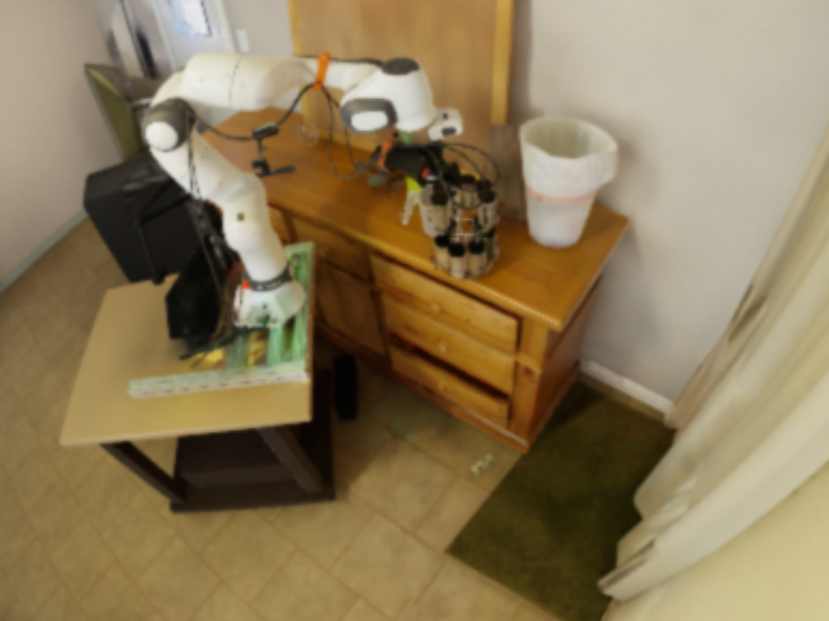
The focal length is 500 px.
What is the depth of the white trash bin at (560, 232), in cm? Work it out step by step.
Actual size ≈ 15.1 cm
Opposite edges: (529, 218), (584, 222)
Apparent size = √((584 − 529)² + (222 − 218)²) = 55 px
Distance = focal length × actual size / apparent size = 500 × 15.1 / 55 = 137.3 cm
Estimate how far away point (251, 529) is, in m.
1.740
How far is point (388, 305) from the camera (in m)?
1.712
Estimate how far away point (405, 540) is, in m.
1.718
